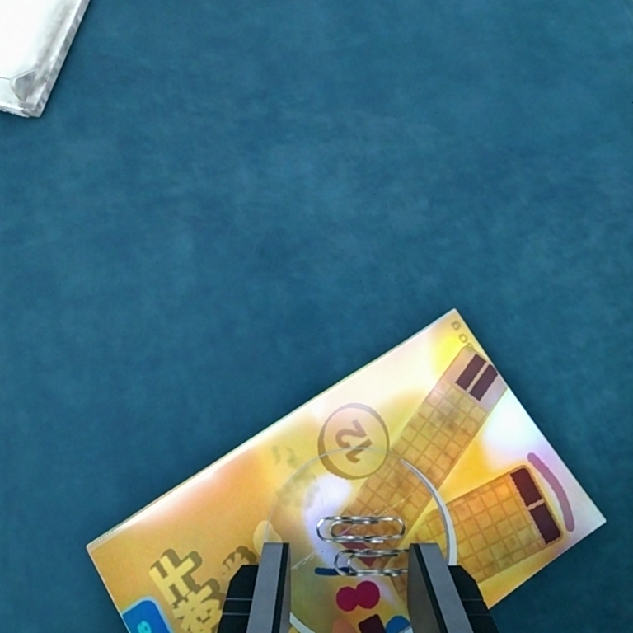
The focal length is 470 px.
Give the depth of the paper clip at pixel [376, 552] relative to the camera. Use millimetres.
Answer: about 152 millimeters
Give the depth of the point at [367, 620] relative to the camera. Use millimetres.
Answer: about 150 millimeters
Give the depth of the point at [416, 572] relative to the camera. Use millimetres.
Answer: about 116 millimeters
